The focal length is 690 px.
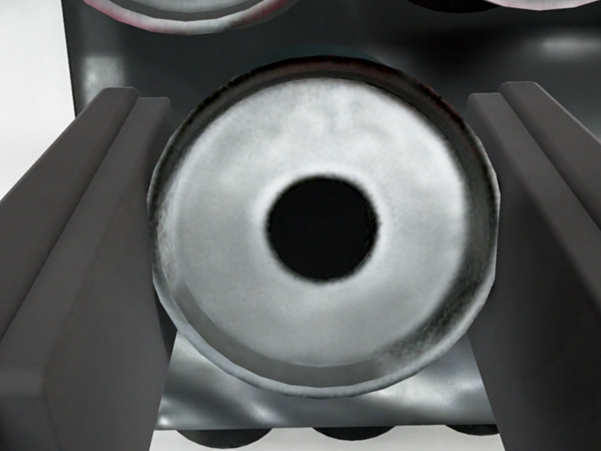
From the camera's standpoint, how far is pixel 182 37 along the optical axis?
0.095 metres

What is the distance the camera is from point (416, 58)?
0.315 ft

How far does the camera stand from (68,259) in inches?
1.72

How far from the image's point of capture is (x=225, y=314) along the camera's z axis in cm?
6.4

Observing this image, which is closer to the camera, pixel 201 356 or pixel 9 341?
pixel 9 341

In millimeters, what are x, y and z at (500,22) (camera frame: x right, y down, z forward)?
(27, -28, 95)

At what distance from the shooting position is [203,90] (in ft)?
0.318

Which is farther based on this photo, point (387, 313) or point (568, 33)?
point (568, 33)

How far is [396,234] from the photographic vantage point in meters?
0.062

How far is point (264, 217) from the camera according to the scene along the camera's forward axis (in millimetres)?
62

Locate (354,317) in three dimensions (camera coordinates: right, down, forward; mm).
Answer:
(5, 9, 64)

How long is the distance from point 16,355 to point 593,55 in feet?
0.286

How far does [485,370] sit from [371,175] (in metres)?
0.021

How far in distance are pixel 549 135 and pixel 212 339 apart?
3.4cm

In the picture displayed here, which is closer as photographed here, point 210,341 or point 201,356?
point 210,341

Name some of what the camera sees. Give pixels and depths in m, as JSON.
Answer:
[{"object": "spool", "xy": [324, 238], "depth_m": 0.075}]

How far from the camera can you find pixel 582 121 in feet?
0.324
